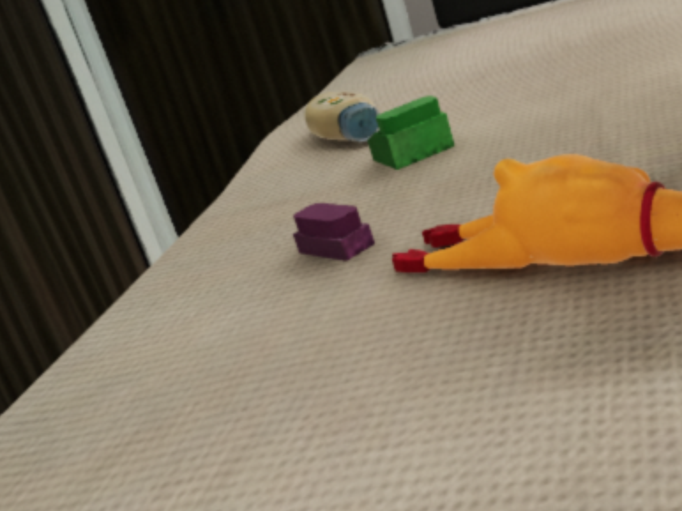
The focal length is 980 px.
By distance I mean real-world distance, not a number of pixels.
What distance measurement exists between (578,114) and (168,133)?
117.5cm

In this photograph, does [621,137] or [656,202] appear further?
[621,137]

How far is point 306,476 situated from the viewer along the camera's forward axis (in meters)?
0.506

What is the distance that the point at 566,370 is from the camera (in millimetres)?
526

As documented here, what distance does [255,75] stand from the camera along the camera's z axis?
75.95 inches

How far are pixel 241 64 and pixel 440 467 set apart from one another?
153.9cm

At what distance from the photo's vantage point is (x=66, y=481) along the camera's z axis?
58.0cm

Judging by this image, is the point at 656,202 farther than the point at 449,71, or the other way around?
the point at 449,71

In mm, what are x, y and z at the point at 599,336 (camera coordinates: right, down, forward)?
(145, 46, 548)

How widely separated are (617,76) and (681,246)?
0.484 metres

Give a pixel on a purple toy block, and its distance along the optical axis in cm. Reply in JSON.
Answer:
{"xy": [341, 221], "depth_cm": 77.2}

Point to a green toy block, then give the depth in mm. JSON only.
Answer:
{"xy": [423, 115], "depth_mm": 961}

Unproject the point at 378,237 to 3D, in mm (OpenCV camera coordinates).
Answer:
(31, -14, 806)

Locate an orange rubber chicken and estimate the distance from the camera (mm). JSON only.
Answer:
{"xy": [553, 218], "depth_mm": 612}

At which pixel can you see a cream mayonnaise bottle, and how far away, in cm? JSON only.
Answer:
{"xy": [325, 121], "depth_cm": 111.9}

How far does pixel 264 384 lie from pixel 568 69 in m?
0.658

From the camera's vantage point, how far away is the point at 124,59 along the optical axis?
1.929m

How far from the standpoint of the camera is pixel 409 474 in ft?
1.573

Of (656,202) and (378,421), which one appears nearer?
(378,421)

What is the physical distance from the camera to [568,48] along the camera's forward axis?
1.222 m

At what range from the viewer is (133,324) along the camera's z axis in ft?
2.604
